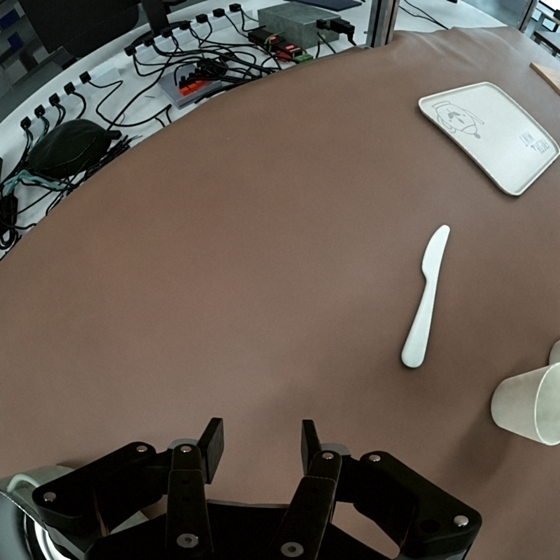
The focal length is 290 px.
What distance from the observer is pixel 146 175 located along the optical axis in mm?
347

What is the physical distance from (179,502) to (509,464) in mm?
358

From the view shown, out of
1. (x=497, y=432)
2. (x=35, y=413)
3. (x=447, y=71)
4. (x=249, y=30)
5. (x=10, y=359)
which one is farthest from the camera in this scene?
(x=249, y=30)

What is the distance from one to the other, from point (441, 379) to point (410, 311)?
0.078 meters

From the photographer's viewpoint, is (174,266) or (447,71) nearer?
(174,266)

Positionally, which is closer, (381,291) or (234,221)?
(381,291)

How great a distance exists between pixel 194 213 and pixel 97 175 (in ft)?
0.678

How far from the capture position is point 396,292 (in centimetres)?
28.0

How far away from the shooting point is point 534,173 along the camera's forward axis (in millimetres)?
326

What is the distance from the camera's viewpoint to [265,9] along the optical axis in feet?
1.480

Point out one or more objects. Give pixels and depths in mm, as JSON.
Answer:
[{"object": "white knife", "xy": [417, 347], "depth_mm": 253}, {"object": "white tray", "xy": [480, 105], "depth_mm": 382}]

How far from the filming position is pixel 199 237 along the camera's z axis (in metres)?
0.311

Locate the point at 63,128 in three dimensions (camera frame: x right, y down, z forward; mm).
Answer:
(-398, -279, 370)

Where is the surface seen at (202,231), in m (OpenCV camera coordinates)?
(-0.087, -0.055, 0.314)

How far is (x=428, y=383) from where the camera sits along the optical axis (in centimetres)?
24.8

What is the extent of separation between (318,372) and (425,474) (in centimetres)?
16.0

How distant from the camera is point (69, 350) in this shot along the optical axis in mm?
273

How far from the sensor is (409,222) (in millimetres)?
306
